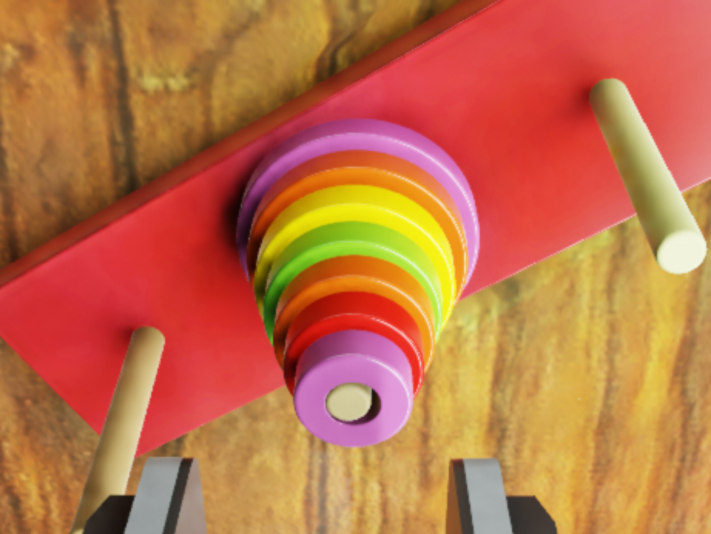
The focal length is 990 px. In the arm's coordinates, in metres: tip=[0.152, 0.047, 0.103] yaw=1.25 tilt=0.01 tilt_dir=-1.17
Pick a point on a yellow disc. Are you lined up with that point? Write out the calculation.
Yellow disc: pixel (404, 213)
Where the gripper would land: (331, 403)
Gap right in the image ≈ 0.013 m
Gap up in the image ≈ 0.017 m
Image right, in the arm's axes = (cos(yaw), sin(yaw)) = (cos(1.25), sin(1.25)) = (0.315, 0.949)
Image up, in the arm's axes = (-sin(yaw), cos(yaw)) = (-0.949, 0.315)
Move = gap right · image right + gap up · image up = 0.013 · (0.315, 0.949) + 0.017 · (-0.949, 0.315) = (-0.012, 0.018) m
Target = tip + move = (0.152, 0.047) + (-0.012, 0.018) = (0.140, 0.065) m
Length of the move = √((-0.012)² + 0.018²) = 0.022 m
Lined up (within 0.02 m)? 0.022 ≥ 0.02, so no
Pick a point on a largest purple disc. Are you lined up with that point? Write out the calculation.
Largest purple disc: pixel (313, 144)
Where the gripper would land: (331, 403)
Gap right in the image ≈ -0.006 m
Gap up in the image ≈ 0.023 m
Image right, in the arm's axes = (cos(yaw), sin(yaw)) = (cos(1.25), sin(1.25)) = (0.315, 0.949)
Image up, in the arm's axes = (-sin(yaw), cos(yaw)) = (-0.949, 0.315)
Move = gap right · image right + gap up · image up = -0.006 · (0.315, 0.949) + 0.023 · (-0.949, 0.315) = (-0.024, 0.002) m
Target = tip + move = (0.152, 0.047) + (-0.024, 0.002) = (0.128, 0.049) m
Length of the move = √((-0.024)² + 0.002²) = 0.024 m
Lined up (within 0.02 m)? 0.024 ≥ 0.02, so no
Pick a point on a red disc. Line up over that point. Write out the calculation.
Red disc: pixel (330, 320)
Where the gripper would land: (331, 403)
Gap right in the image ≈ -0.001 m
Gap up in the image ≈ 0.011 m
Image right, in the arm's axes = (cos(yaw), sin(yaw)) = (cos(1.25), sin(1.25)) = (0.315, 0.949)
Image up, in the arm's axes = (-sin(yaw), cos(yaw)) = (-0.949, 0.315)
Move = gap right · image right + gap up · image up = -0.001 · (0.315, 0.949) + 0.011 · (-0.949, 0.315) = (-0.011, 0.003) m
Target = tip + move = (0.152, 0.047) + (-0.011, 0.003) = (0.141, 0.050) m
Length of the move = √((-0.011)² + 0.003²) = 0.011 m
Lined up already (within 0.02 m)? 0.011 < 0.02, so yes
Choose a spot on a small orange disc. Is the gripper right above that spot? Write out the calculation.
Small orange disc: pixel (377, 281)
Where the gripper would land: (331, 403)
Gap right in the image ≈ 0.007 m
Gap up in the image ≈ 0.014 m
Image right, in the arm's axes = (cos(yaw), sin(yaw)) = (cos(1.25), sin(1.25)) = (0.315, 0.949)
Image up, in the arm's axes = (-sin(yaw), cos(yaw)) = (-0.949, 0.315)
Move = gap right · image right + gap up · image up = 0.007 · (0.315, 0.949) + 0.014 · (-0.949, 0.315) = (-0.011, 0.011) m
Target = tip + move = (0.152, 0.047) + (-0.011, 0.011) = (0.141, 0.058) m
Length of the move = √((-0.011)² + 0.011²) = 0.016 m
Lined up (within 0.02 m)? 0.016 < 0.02, so yes
